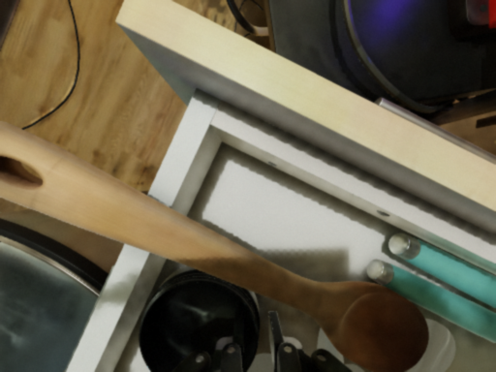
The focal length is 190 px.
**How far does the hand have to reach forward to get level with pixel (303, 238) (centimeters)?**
0.5 cm

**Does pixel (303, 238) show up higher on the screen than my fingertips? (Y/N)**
Y

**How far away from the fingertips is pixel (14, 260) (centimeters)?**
33.5 cm

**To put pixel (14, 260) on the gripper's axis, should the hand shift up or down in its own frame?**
up

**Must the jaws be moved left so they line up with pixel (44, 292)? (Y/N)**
Y

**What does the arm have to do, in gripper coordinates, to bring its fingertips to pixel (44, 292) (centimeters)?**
left: 28.3 cm; down: 2.2 cm; forward: 9.5 cm

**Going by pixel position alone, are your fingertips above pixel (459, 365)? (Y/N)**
Y

